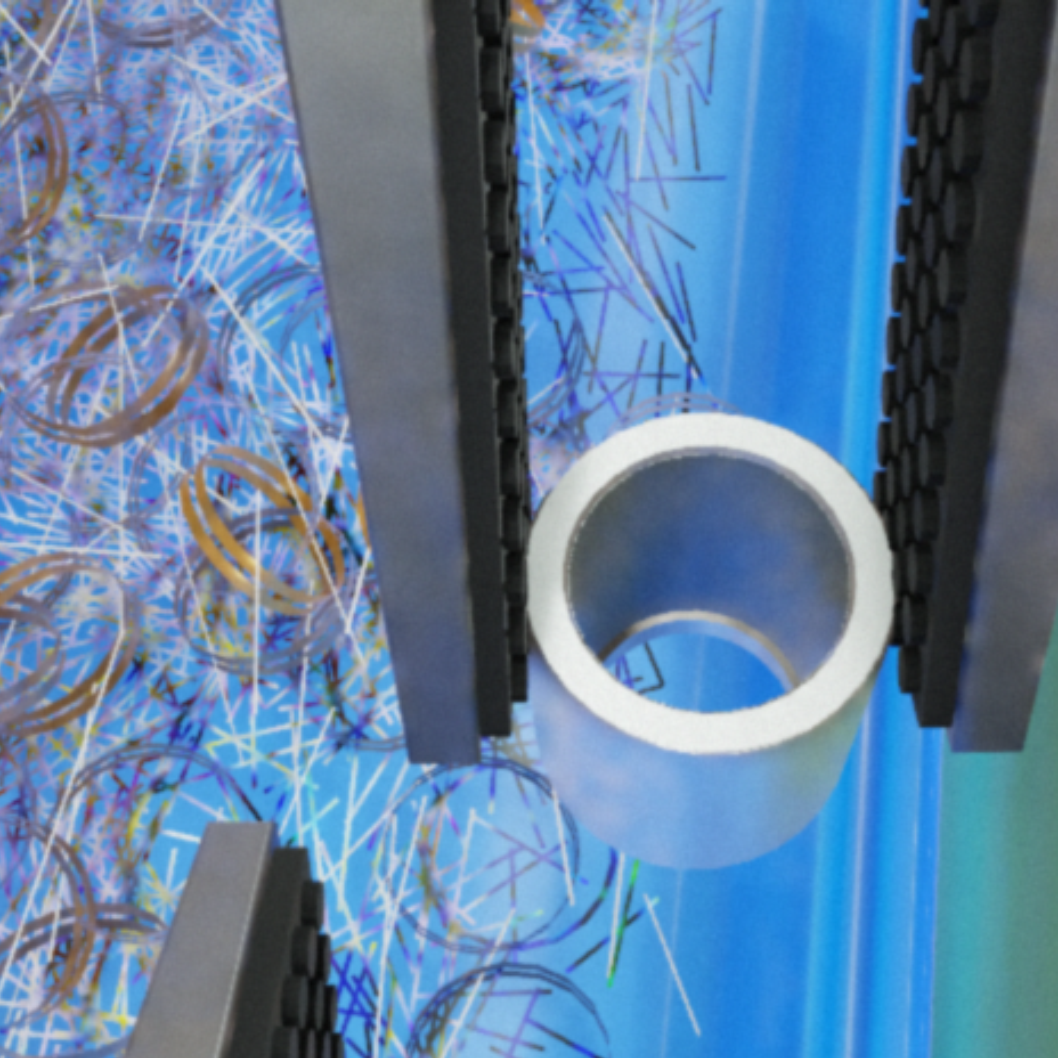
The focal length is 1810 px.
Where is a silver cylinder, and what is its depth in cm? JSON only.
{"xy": [635, 543], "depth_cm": 13.3}
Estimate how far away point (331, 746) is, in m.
0.244
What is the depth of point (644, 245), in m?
0.280
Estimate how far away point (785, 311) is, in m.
0.266
